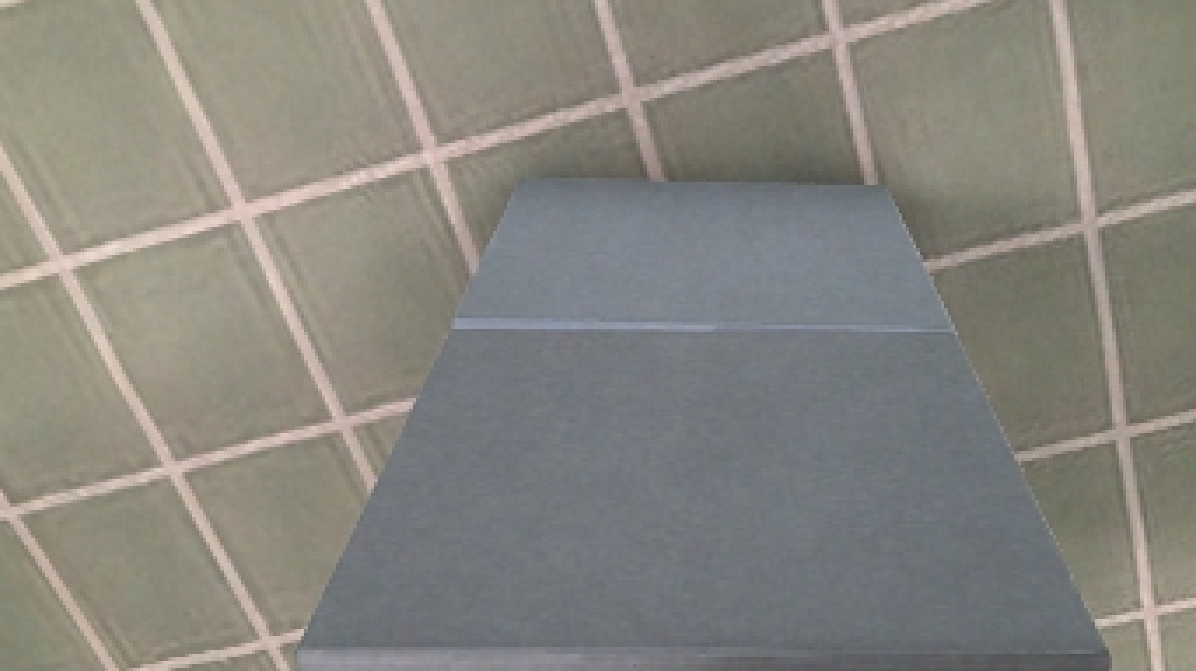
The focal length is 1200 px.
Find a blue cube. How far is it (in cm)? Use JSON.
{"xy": [816, 274], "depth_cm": 18.4}
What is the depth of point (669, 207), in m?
0.21
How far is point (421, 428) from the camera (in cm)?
13.8
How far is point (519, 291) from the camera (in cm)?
17.4
